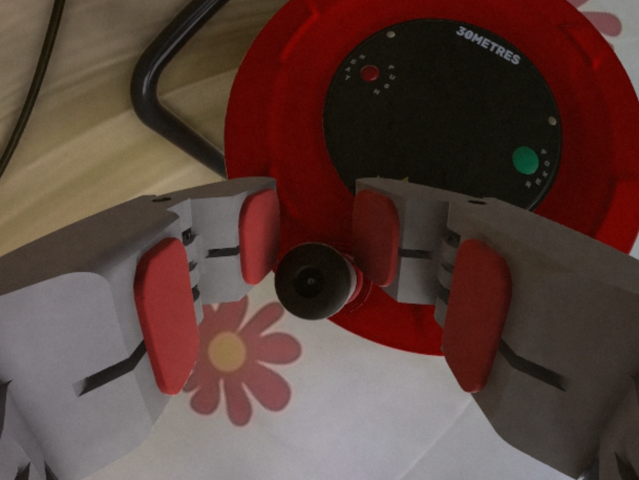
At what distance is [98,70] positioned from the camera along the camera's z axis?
0.553 feet

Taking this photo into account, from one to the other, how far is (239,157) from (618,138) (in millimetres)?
206

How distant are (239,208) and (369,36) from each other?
0.143 m

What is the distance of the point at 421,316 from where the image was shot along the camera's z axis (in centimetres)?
14.6

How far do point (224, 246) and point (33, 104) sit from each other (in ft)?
0.514

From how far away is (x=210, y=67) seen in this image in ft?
0.776

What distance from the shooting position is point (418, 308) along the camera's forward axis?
0.147 meters

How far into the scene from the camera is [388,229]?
0.105 meters

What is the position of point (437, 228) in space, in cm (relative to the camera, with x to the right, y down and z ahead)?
(3.5, -0.3, 9.9)

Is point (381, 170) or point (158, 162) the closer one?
point (381, 170)

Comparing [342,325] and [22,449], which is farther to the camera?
[342,325]

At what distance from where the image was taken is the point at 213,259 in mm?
102

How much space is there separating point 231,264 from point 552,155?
0.529 ft

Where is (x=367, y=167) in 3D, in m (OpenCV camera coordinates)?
(0.024, -0.036, 0.169)

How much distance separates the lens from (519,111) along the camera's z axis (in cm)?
15.2

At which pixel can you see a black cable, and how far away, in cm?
(17, 136), 13.7 cm

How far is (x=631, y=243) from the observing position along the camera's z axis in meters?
0.122

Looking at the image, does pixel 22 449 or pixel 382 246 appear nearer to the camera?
pixel 22 449
